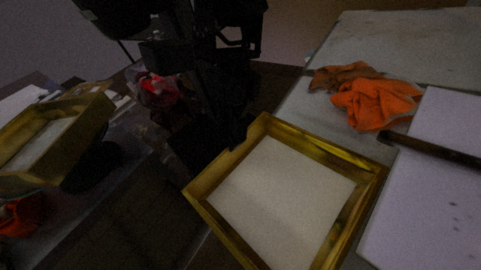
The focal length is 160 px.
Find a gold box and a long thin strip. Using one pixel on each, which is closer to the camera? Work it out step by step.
Gold box: pixel (298, 205), depth: about 31.4 cm
Long thin strip: pixel (467, 163), depth: about 18.5 cm
Compare the depths: 18.5 < 31.4
Closer: long thin strip
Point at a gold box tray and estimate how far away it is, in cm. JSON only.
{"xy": [58, 132], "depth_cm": 48.4}
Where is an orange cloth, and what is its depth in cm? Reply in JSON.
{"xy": [374, 105], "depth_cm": 38.3}
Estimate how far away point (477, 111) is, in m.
0.231
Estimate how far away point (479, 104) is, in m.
0.237
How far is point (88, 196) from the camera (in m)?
0.467
